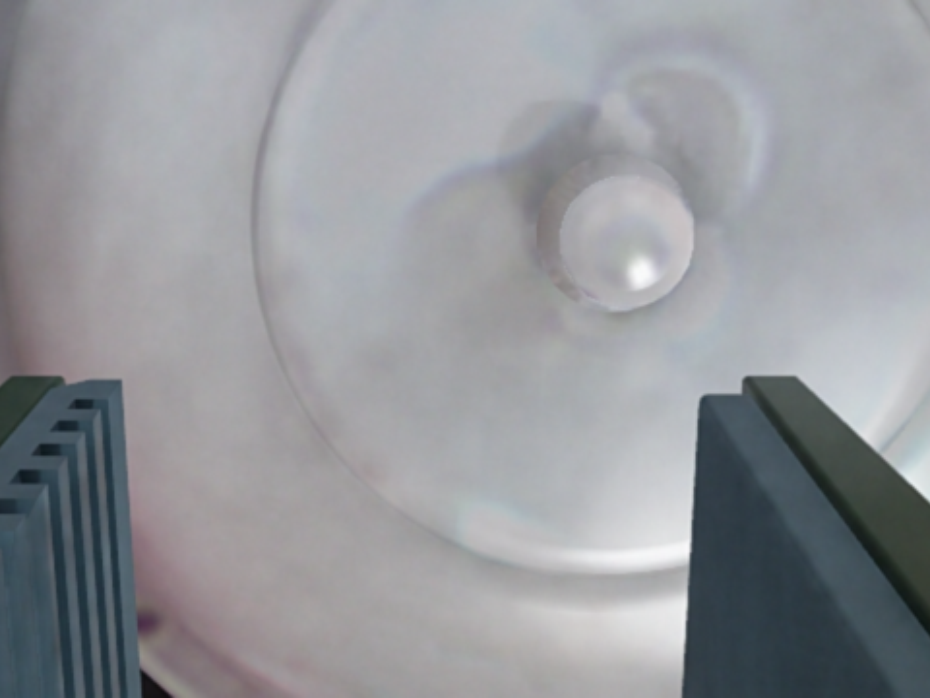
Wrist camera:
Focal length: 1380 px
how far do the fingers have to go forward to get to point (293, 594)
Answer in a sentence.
The approach depth from the fingertips to point (293, 594) is about 6.4 cm.
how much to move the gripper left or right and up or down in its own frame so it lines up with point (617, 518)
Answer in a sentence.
To line the gripper up with point (617, 518) in its own frame, it should move 2.3 cm right and 2.2 cm down.
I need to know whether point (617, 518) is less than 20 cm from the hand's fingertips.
yes
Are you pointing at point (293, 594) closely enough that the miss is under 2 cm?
no
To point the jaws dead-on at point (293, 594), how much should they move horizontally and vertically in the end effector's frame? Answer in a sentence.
To center point (293, 594) on the tool axis, the gripper moves 1.4 cm left and 3.4 cm down.
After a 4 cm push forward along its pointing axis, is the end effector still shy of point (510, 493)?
yes
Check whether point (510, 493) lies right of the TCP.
yes
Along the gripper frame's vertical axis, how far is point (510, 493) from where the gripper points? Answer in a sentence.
The up/down offset of point (510, 493) from the tool axis, in the end effector's frame, is 1.9 cm down.
